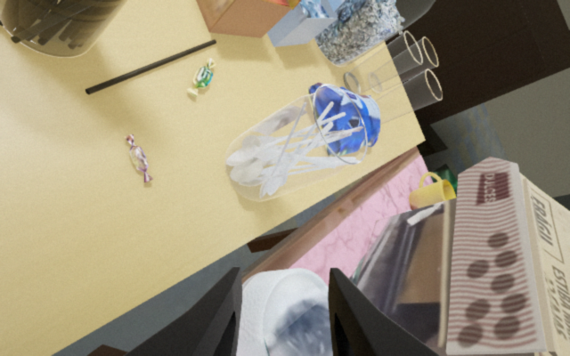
<question>The black straw at pixel column 126, row 75 vs the drinking glass at pixel column 389, row 106, which is nearer the lens?</question>
<answer>the black straw</answer>
<question>closer one? pixel column 512, row 271 / pixel column 347, row 353</question>
<answer>pixel column 347, row 353</answer>
<question>So how far away from us is the wrapped candy at pixel column 141, row 156 in this picture?</question>
<answer>31.7 centimeters</answer>
